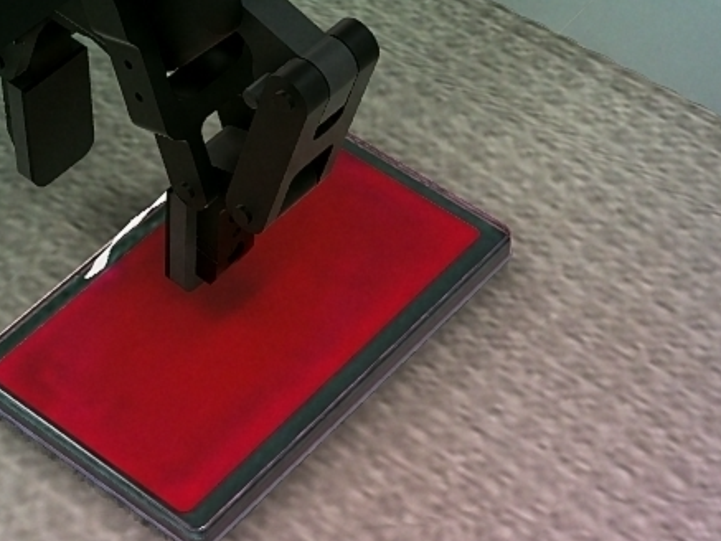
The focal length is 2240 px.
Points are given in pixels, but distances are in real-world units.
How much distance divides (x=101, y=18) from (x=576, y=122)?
17.6 centimetres

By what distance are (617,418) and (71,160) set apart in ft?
0.52

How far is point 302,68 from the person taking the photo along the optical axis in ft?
1.56

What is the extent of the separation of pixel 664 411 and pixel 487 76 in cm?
12.6

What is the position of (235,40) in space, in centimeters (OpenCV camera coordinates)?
(-2.9, -5.4, 52.2)

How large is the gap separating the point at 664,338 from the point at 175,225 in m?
0.13

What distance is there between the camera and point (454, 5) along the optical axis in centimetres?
65.5

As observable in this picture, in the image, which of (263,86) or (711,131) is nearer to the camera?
(263,86)

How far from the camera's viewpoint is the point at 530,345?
0.57 metres

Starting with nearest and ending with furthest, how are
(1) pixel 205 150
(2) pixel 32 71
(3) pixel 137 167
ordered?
(1) pixel 205 150 → (2) pixel 32 71 → (3) pixel 137 167

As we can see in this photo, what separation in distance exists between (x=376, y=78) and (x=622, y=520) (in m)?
0.16

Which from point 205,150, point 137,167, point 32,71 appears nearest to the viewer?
point 205,150

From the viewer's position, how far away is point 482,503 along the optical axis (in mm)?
539

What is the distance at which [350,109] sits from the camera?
1.644 ft

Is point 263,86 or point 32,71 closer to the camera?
point 263,86

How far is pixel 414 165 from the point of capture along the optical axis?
0.61 metres

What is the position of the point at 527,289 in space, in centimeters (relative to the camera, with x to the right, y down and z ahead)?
(4.3, 0.5, 58.3)

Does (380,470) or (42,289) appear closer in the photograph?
(380,470)

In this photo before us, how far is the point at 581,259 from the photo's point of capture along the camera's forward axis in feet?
1.94

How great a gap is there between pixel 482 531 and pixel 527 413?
38mm

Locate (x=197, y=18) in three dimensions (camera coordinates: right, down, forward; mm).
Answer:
(-35, -54, 484)

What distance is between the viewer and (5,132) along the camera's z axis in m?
0.62

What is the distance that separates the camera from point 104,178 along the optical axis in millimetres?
609
